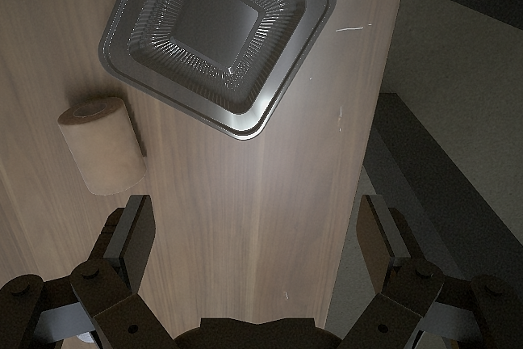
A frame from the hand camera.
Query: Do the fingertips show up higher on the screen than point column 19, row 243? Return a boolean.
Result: True.
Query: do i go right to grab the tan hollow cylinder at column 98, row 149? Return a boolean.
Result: false
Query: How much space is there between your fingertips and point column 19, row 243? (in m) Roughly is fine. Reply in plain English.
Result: Approximately 0.44 metres.
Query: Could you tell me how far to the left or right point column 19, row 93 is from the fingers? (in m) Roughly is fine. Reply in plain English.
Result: Close to 0.23 metres to the left.
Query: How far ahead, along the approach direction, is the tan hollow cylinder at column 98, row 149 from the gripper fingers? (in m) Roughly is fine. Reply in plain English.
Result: 0.17 metres more.
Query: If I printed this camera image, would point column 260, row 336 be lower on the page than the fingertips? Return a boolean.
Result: True.
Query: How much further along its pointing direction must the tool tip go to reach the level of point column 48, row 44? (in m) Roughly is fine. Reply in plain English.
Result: Roughly 0.23 metres.
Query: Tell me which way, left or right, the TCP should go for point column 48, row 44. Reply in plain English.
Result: That's left.
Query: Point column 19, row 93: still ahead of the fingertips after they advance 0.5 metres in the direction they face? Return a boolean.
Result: false
